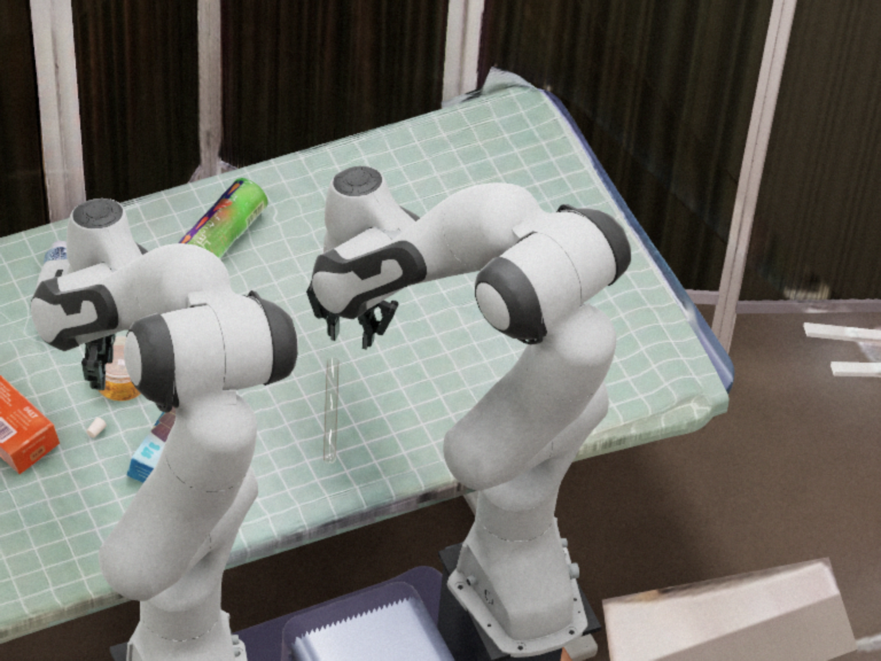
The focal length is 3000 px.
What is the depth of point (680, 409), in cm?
457.8
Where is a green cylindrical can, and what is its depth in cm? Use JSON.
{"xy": [238, 197], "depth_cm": 472.4}
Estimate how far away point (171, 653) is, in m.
4.089
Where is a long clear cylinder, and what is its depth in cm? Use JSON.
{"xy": [329, 395], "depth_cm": 453.0}
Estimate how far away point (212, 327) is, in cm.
369.2
